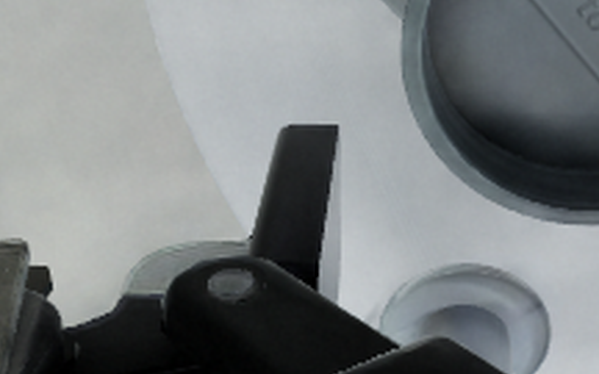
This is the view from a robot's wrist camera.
Operator: From the camera, how far is the surface at <456, 6>?
1: 5.4 centimeters 2: 21.0 centimeters 3: 10.6 centimeters
Robot: 2
Operator: How far does the camera sit from the surface at <458, 62>?
1: 38.3 centimeters 2: 21.6 centimeters 3: 68.1 centimeters 4: 120.9 centimeters
Robot: 2
Operator: So how far is the surface at <18, 283> from the surface at <572, 220>?
1: 26.7 centimeters 2: 54.3 centimeters 3: 13.1 centimeters
Robot: 3
Operator: Please estimate how far the surface at <458, 62> lies from the surface at <497, 123>.
1: 1.4 centimeters 2: 3.0 centimeters
Robot: 1
Operator: From the camera, how far is the surface at <178, 347>?
1: 1.6 centimeters 2: 5.8 centimeters 3: 3.0 centimeters 4: 11.0 centimeters
Robot: 4
Operator: Depth to the surface at <18, 283>, please.
1: 10.4 centimeters 2: 40.8 centimeters 3: 20.6 centimeters 4: 80.6 centimeters
Robot: 1
Operator: Which is closer to where the photo was taken from, the surface at <497, 123> or the surface at <181, 283>?
1: the surface at <497, 123> 2: the surface at <181, 283>
Robot: 2
Operator: distance from camera to the surface at <572, 220>?
1: 21.5 centimeters 2: 42.4 centimeters
Robot: 1
